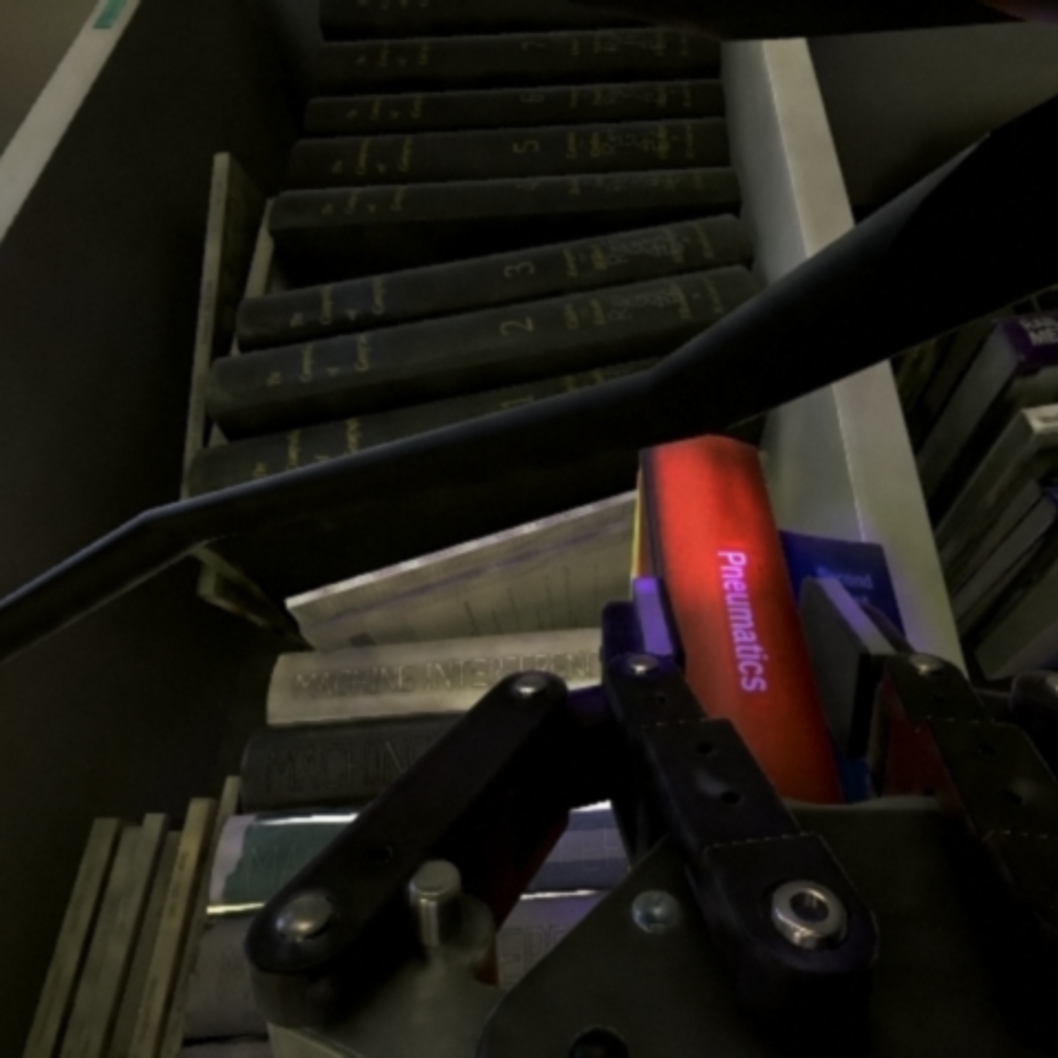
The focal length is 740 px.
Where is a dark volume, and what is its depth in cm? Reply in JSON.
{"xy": [567, 56], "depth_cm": 51.0}
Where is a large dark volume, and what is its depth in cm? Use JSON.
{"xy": [611, 265], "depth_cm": 40.4}
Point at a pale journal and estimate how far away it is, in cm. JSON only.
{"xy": [426, 569], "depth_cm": 35.2}
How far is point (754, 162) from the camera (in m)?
0.418
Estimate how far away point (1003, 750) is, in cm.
9.1
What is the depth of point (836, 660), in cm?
13.9
